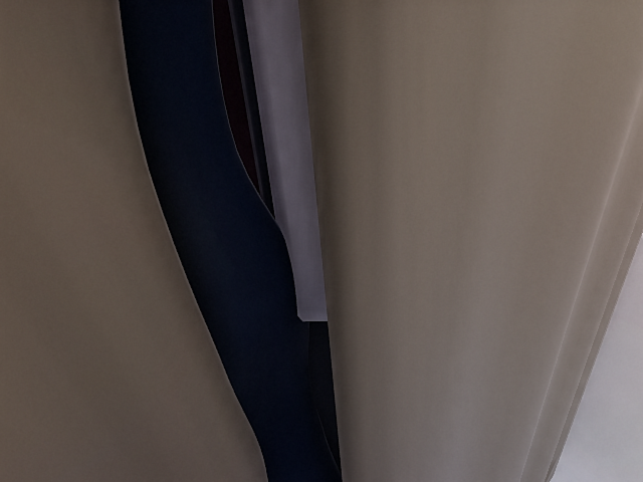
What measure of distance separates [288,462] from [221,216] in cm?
15.2

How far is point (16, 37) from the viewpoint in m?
0.025

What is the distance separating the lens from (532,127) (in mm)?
66

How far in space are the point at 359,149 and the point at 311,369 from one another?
0.491 ft

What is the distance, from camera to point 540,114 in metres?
0.066

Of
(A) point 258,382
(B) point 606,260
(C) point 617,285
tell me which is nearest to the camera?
(A) point 258,382

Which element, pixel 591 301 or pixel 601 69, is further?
pixel 591 301

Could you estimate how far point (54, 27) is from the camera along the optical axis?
2.9cm

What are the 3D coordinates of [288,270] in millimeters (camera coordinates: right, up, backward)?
(-15, -14, -97)

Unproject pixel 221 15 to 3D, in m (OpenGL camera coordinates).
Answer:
(-0.058, 0.130, -0.119)

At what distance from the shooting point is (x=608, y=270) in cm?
15.8

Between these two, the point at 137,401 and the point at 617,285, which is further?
the point at 617,285

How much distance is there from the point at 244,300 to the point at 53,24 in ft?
0.239

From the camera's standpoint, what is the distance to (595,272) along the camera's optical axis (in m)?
0.151

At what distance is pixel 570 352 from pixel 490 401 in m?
0.138

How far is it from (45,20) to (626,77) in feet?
0.548

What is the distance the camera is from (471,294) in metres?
0.068

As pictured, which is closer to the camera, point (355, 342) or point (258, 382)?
point (355, 342)

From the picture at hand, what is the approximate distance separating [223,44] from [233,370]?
175 millimetres

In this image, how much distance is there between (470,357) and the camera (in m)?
0.081

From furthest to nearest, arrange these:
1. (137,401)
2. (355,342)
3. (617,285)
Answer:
(617,285)
(355,342)
(137,401)

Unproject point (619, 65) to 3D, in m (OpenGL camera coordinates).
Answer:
(0.109, 0.064, -0.076)

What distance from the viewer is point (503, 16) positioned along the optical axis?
45 mm
